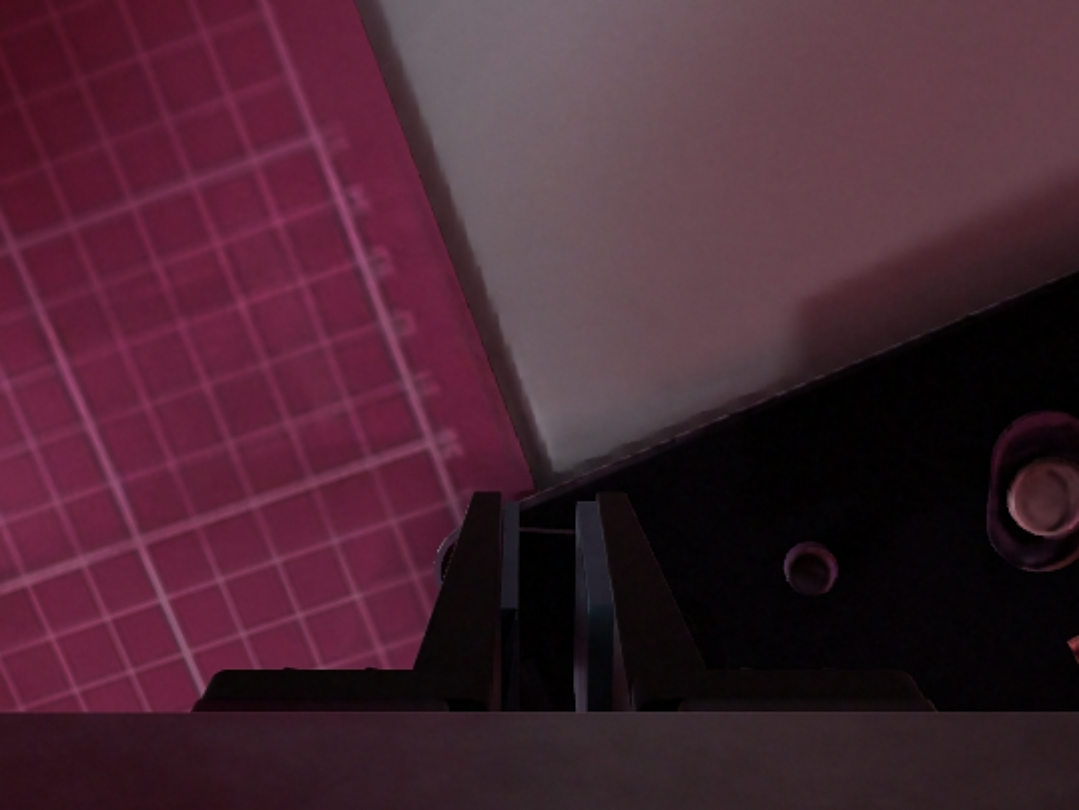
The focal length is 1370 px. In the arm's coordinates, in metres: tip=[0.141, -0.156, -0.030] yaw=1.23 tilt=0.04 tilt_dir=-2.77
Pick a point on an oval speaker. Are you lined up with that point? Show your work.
Oval speaker: pixel (1033, 448)
Where the gripper would land: (549, 543)
Gap right in the image ≈ 0.074 m
Gap up in the image ≈ 0.018 m
Image right, in the arm's axes = (cos(yaw), sin(yaw)) = (cos(1.23), sin(1.23)) = (0.334, 0.942)
Image up, in the arm's axes = (-sin(yaw), cos(yaw)) = (-0.942, 0.334)
Move = gap right × image right + gap up × image up = 0.074 × (0.334, 0.942) + 0.018 × (-0.942, 0.334) = (0.008, 0.076) m
New position = tip + move = (0.141, -0.156) + (0.008, 0.076) = (0.149, -0.080) m
Distance to move = √(0.008² + 0.076²) = 0.076 m
Lined up (within 0.02 m)? 0.076 ≥ 0.02, so no
